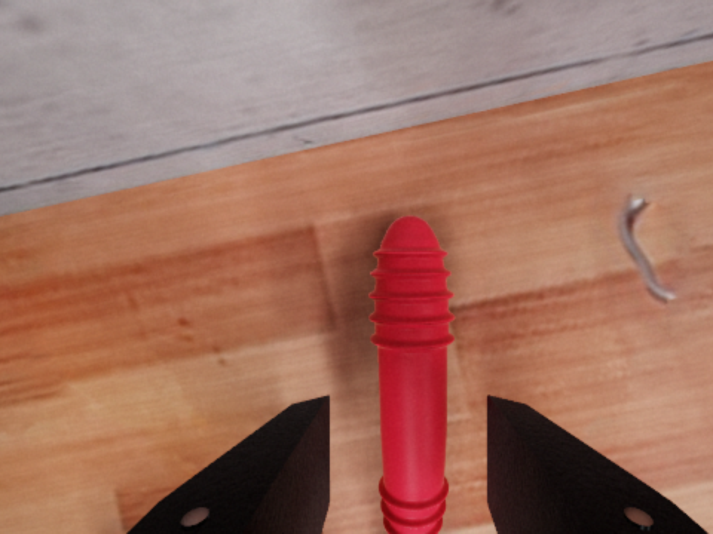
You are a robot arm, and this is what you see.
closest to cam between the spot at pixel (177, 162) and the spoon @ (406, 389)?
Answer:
spoon @ (406, 389)
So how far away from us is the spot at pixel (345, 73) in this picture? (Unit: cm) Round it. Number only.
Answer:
6
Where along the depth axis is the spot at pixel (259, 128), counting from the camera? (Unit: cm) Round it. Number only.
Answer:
8
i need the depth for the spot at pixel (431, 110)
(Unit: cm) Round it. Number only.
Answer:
8
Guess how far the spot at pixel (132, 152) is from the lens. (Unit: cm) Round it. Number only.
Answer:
8
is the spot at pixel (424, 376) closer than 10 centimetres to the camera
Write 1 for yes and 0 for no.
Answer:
1
